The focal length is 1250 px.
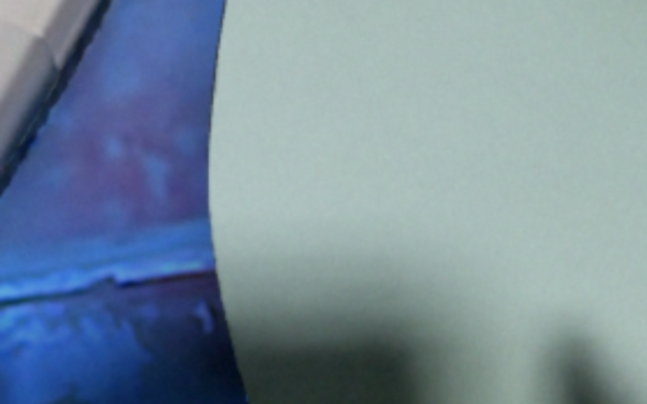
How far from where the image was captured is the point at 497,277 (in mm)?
203

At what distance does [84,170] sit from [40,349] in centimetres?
3.2

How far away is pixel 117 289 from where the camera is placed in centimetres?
21.6

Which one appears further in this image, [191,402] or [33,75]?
[191,402]

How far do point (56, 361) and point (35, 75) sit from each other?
5.1 centimetres

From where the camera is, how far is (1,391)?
216 mm

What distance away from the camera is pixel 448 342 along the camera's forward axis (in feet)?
0.669

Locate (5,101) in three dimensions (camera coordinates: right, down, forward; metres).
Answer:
(-0.051, -0.016, 0.199)

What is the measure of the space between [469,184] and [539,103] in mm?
17

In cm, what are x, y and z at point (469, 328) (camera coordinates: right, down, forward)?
(2.4, 2.0, 20.4)

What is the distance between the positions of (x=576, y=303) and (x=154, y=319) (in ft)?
0.234

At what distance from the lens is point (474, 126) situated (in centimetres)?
19.8

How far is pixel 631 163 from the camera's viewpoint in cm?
20.2

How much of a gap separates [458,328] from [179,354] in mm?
50

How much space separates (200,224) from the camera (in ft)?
0.706

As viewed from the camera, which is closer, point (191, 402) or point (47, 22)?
point (47, 22)

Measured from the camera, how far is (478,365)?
0.205 meters

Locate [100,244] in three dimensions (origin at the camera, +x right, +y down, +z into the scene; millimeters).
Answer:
(-38, 7, 214)

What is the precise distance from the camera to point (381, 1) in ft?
0.634
